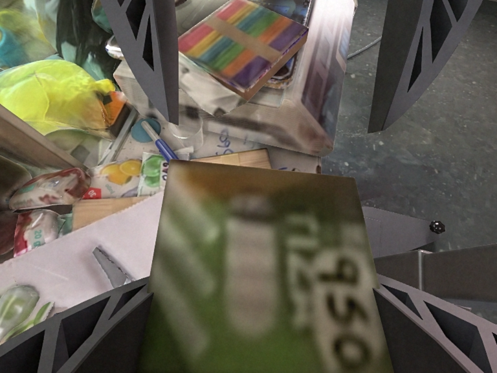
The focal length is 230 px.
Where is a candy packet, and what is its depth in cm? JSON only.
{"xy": [48, 184], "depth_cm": 26.8}
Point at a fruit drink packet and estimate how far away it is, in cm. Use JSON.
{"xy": [104, 175], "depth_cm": 30.3}
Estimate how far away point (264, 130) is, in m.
0.32
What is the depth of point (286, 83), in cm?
25.3
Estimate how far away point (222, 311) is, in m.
0.06
